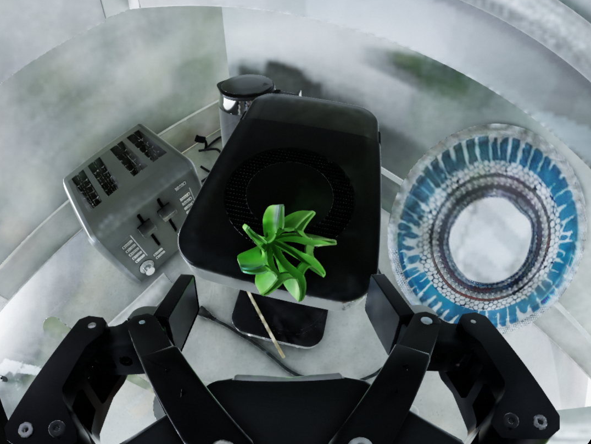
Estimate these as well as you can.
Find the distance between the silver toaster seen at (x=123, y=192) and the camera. 40.9cm.
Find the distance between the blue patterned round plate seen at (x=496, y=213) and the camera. 38.9cm.
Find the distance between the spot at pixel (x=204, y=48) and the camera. 59.5cm.
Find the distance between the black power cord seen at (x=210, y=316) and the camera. 47.1cm.
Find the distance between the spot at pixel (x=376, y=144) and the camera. 28.5cm.
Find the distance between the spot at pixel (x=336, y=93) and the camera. 54.8cm.
